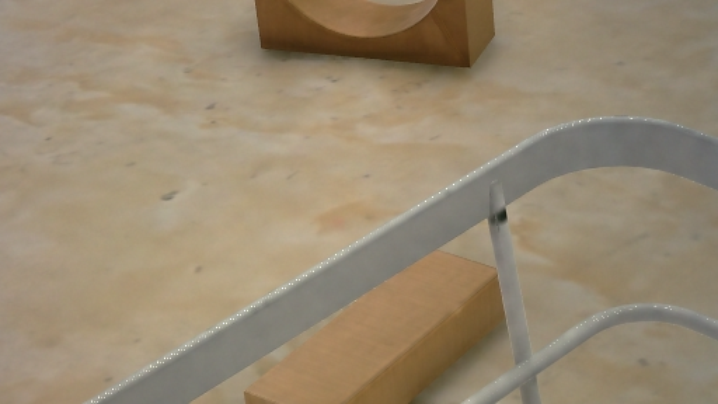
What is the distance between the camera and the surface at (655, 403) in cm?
Approximately 49.5 centimeters.

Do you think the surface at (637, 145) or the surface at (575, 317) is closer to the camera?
The surface at (637, 145).

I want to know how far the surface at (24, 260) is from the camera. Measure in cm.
Approximately 58.3 centimeters.

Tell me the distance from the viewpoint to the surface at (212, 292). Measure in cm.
Approximately 55.8 centimeters.

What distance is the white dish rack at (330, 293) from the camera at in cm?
Approximately 34.2 centimeters.

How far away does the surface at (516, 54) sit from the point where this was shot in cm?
Approximately 66.6 centimeters.

